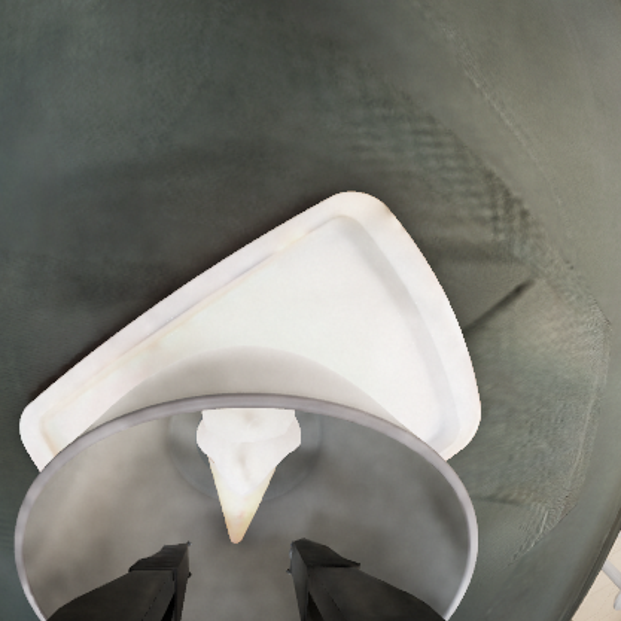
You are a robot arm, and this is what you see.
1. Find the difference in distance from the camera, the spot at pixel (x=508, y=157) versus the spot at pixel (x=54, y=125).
4.3 cm
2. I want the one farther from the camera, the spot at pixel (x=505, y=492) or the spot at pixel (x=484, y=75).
the spot at pixel (x=505, y=492)
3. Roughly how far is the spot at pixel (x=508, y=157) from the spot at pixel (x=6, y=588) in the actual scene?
44.5 cm
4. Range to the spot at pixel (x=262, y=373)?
8.5 cm
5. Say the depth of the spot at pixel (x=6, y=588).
17.1 cm
